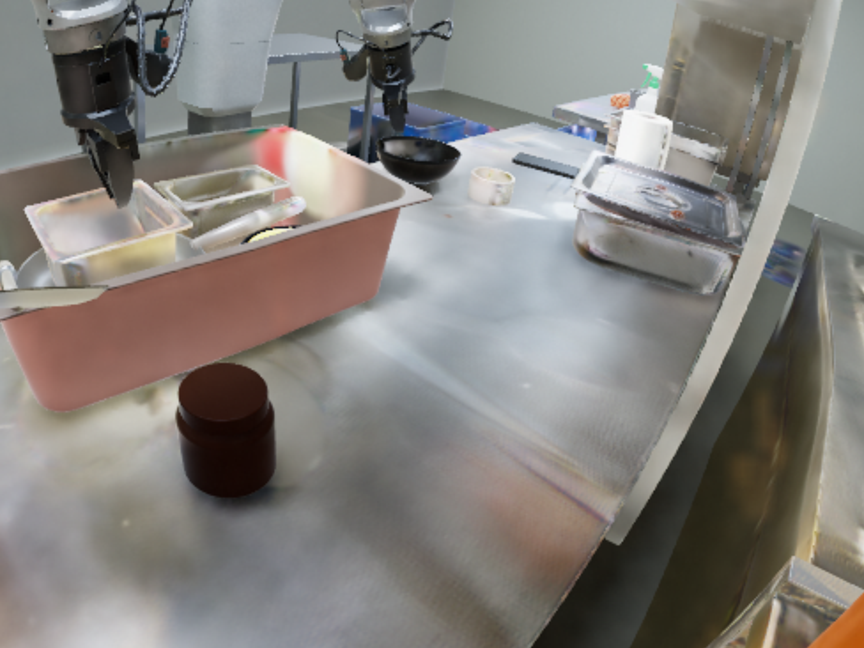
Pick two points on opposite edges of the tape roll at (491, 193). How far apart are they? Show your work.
True size: about 8.8 cm
Edges: (469, 182), (513, 190)
Apparent size = sqrt((513 - 469)^2 + (190 - 182)^2) = 45 px
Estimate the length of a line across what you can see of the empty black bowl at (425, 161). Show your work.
True size: about 15.0 cm
Edges: (380, 161), (458, 161)
Apparent size = 458 - 380 = 78 px
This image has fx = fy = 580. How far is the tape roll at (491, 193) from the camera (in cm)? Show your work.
Distance = focal length * true size / apparent size = 580 * 8.8 / 45 = 113.4 cm
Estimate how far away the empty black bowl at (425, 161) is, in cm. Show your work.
Distance = focal length * true size / apparent size = 580 * 15.0 / 78 = 111.5 cm
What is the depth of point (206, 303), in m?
0.541
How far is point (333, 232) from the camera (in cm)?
62.4
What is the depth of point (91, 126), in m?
0.443
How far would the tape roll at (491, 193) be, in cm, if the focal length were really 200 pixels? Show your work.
Distance = focal length * true size / apparent size = 200 * 8.8 / 45 = 39.1 cm
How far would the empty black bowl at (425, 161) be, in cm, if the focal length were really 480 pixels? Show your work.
Distance = focal length * true size / apparent size = 480 * 15.0 / 78 = 92.3 cm
